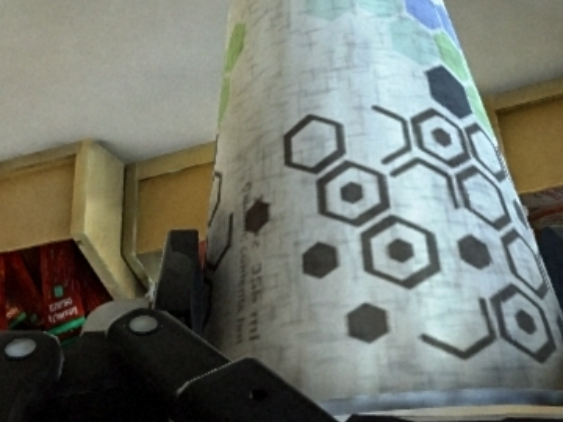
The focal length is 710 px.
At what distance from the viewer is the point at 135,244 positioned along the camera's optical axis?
0.35 metres

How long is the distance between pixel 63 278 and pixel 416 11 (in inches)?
9.14

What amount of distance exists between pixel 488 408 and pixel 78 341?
10.9 cm

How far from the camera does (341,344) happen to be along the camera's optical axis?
12.0 cm

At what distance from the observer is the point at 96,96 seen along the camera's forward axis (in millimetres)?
311

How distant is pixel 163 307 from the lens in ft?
0.40

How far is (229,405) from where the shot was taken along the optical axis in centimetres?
8.9

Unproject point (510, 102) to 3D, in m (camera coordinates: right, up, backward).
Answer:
(0.102, 0.049, -0.320)

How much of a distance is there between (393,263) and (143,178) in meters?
0.25

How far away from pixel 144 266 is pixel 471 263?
246 millimetres

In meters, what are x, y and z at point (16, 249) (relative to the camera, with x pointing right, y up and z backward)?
(-0.127, -0.018, -0.337)

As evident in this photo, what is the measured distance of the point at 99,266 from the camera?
0.33 metres

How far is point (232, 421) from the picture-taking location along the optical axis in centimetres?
8.7

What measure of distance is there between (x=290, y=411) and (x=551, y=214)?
30.8 cm

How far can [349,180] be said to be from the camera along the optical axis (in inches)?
5.34

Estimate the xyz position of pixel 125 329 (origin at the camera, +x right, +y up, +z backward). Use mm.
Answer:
(-25, -19, -112)

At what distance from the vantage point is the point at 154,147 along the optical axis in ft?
1.17
